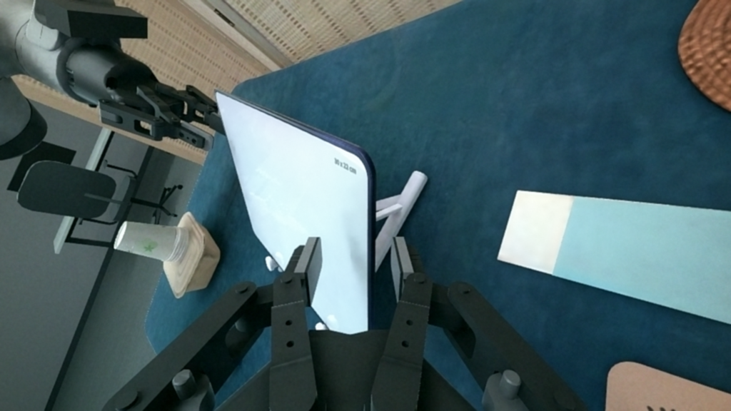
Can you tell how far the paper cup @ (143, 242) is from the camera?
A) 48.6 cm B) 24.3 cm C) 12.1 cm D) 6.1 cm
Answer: A
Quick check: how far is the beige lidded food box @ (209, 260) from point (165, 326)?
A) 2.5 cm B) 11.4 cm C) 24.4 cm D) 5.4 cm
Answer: C
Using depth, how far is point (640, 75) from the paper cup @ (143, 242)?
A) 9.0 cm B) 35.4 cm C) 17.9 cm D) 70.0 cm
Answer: D
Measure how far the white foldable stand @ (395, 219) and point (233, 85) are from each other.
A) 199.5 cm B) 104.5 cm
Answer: B
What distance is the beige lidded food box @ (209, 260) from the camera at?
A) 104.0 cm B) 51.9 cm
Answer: B
